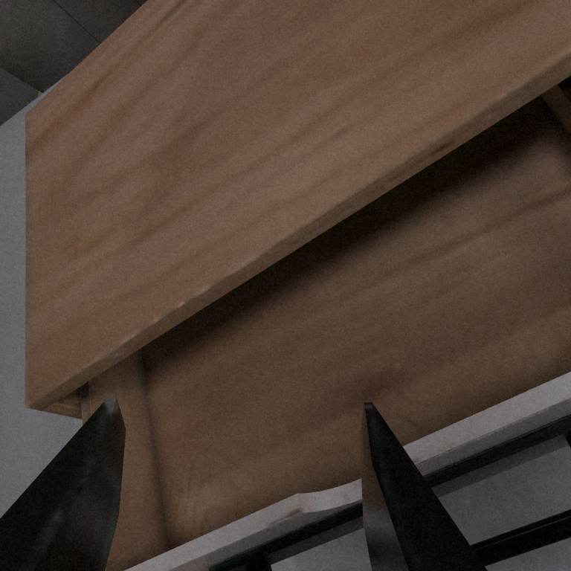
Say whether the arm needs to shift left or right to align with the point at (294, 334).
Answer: Right
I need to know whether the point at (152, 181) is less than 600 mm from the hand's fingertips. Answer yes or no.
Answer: Yes
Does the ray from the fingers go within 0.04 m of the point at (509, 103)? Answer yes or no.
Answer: No
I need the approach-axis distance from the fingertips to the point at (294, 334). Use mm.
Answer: 176 mm
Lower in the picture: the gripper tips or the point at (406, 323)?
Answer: The gripper tips
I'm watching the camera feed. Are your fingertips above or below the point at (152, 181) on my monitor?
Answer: Below
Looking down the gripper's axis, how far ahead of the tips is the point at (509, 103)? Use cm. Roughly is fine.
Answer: 16 cm
